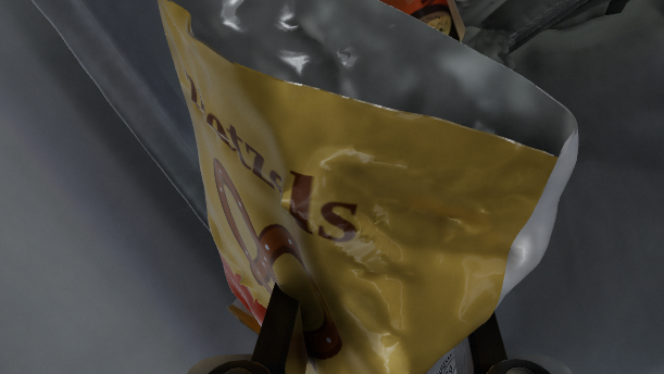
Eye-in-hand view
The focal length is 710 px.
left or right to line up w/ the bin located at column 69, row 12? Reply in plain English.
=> The bin located at column 69, row 12? left.
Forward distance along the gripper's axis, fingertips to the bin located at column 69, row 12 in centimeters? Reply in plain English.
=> Looks like 17.2 centimeters.
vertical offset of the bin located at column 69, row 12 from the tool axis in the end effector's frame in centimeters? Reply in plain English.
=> Should be 5.8 centimeters up.
